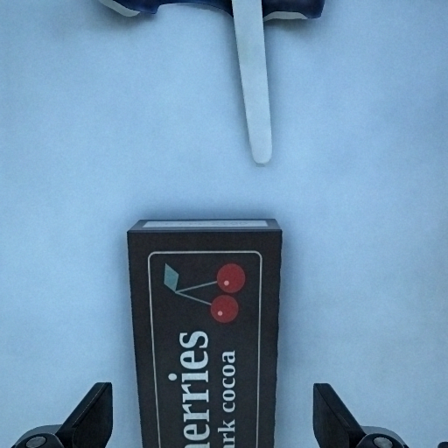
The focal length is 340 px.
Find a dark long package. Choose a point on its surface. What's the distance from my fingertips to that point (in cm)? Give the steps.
Where the fingertips would meet: pixel (214, 387), depth ~ 15.8 cm
Dark long package: pixel (219, 397), depth ~ 15.8 cm
Forward = object depth - fingertip depth = 15.8 - 15.8 = 0.0 cm
Right of the fingertips ~ 0.2 cm
Down from the fingertips ~ 0.5 cm
Distance = sqrt(forward**2 + right**2 + down**2) = sqrt(0.0**2 + 0.2**2 + 0.5**2) = 0.5 cm
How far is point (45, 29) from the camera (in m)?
0.14
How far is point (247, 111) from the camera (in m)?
0.14
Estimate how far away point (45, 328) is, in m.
0.17
